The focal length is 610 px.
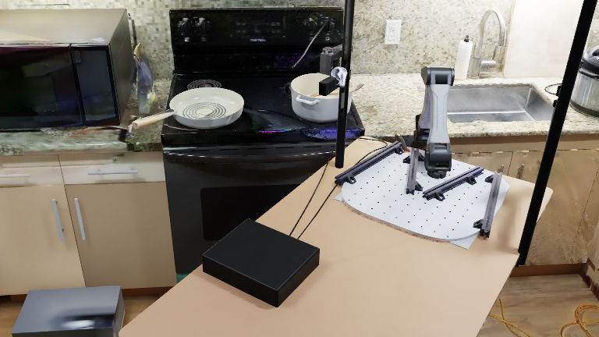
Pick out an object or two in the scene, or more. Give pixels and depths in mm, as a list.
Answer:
- frying pan (190, 96): 2435 mm
- white soap bottle (467, 48): 2779 mm

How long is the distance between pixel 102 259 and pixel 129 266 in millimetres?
118

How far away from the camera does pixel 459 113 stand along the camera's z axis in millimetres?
2907

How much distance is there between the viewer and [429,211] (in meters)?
1.813

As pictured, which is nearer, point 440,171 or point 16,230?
point 440,171

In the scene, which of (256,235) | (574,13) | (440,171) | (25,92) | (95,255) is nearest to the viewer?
(256,235)

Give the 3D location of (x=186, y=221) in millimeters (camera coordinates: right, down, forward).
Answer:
(-453, 210, 2413)

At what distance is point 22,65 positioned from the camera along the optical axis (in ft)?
7.213

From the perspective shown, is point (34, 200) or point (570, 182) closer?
point (34, 200)

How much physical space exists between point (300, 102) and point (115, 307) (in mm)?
1152

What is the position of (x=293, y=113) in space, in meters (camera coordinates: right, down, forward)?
(-0.023, -0.218, 2.399)

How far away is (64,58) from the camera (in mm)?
2200

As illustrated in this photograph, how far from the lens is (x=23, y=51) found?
2.174 m

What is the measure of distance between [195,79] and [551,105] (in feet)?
5.184

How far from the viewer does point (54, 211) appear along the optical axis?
2.403 metres

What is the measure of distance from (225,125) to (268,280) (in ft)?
3.008

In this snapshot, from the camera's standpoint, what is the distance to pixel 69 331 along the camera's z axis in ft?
7.910

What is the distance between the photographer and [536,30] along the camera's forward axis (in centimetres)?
282.2
